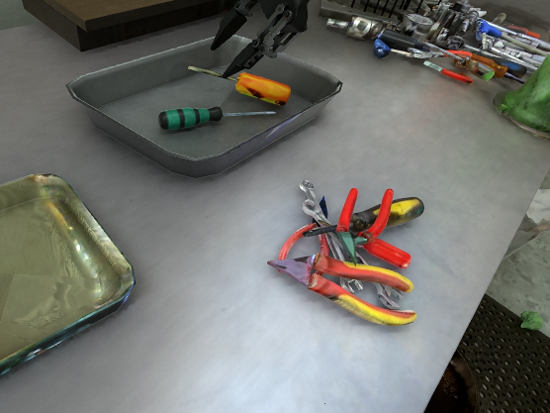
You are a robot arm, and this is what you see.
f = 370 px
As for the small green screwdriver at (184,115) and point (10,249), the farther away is the small green screwdriver at (184,115).
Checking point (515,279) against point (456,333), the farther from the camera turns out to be point (515,279).
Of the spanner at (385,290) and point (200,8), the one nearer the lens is the spanner at (385,290).
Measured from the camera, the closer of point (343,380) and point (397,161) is point (343,380).
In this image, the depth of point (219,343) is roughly 34.0 cm.
